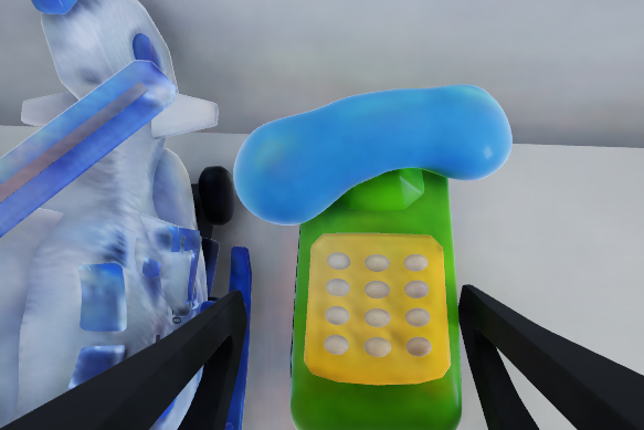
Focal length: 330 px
Question: If the gripper moves 90 mm in the direction it points, is it still short of the surface at (208,109), or not? (Y/N)
Answer: N.

Question: Distance of the surface at (456,87) from the gripper fingertips, in millimeters?
Answer: 75 mm.

Question: How much should the hand move in the plane normal to the approach direction to point right at the surface at (208,109), in millimeters?
Answer: Left: 53 mm and up: 56 mm.

